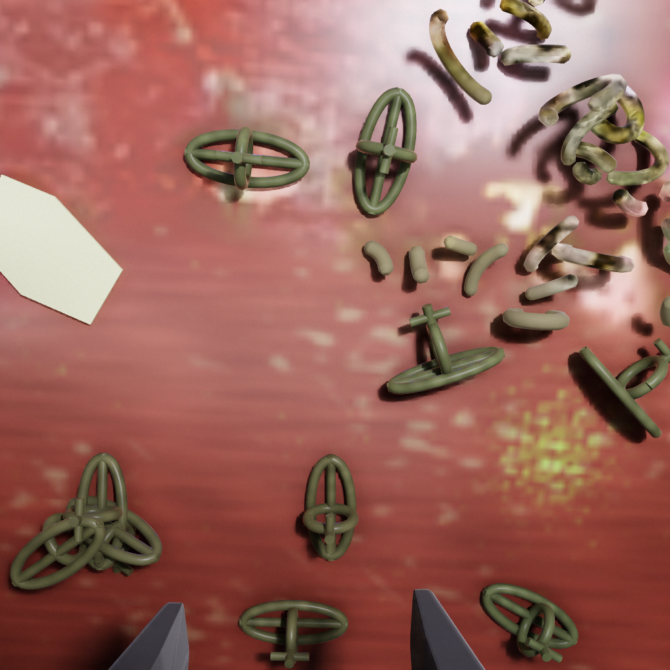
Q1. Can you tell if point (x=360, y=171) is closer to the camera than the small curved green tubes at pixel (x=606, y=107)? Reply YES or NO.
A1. NO.

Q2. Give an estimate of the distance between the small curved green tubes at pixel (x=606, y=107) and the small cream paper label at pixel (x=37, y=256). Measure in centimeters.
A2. 13.7 cm.

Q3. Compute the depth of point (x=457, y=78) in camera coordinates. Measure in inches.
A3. 6.6 in.

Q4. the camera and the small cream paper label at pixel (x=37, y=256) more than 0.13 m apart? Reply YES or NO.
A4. YES.

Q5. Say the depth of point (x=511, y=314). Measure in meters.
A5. 0.176 m.

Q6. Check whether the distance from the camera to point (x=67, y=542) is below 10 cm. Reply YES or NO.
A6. NO.

